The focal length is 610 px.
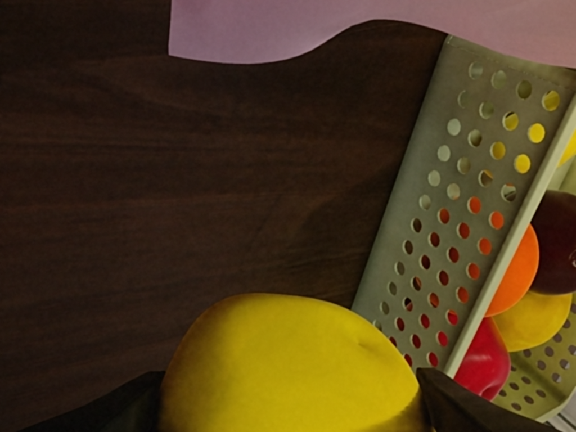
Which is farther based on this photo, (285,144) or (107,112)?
(285,144)

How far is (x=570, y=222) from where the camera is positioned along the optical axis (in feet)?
1.207

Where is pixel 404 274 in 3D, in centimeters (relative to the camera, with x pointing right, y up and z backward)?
(6.6, -3.3, -34.6)

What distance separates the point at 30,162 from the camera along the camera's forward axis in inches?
8.56

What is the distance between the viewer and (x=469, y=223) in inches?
11.93

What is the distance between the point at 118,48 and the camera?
0.214 meters

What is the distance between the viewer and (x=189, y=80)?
23.6 centimetres

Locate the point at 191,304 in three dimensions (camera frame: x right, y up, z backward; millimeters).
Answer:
(-48, -44, -305)

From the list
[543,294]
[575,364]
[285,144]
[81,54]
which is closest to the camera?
[81,54]

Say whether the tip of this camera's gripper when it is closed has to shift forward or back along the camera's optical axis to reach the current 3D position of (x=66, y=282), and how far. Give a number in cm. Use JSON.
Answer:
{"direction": "forward", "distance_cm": 9.6}

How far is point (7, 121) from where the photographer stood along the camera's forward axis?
205mm

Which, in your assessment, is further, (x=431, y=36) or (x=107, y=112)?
(x=431, y=36)

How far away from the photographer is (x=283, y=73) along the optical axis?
0.855 ft

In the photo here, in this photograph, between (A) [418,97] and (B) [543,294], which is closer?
(A) [418,97]

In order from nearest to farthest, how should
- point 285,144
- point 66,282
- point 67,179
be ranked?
point 67,179 < point 66,282 < point 285,144

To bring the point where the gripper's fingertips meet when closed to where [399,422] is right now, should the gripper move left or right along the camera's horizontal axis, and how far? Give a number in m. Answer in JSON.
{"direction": "right", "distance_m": 0.022}

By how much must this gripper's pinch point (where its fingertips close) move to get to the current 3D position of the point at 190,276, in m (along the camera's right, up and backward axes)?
(-0.048, 0.017, -0.136)

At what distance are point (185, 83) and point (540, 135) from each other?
0.690ft

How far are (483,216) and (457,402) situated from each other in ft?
0.609

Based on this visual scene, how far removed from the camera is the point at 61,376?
0.922 ft

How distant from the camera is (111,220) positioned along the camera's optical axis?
251mm

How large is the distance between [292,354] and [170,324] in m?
0.190

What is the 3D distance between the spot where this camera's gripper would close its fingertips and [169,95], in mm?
129

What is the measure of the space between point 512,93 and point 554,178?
20.2 cm

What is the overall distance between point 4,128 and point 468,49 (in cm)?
21.0

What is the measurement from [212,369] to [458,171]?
8.50 inches

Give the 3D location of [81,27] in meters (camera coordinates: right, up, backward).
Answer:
(-0.069, 0.063, -0.203)
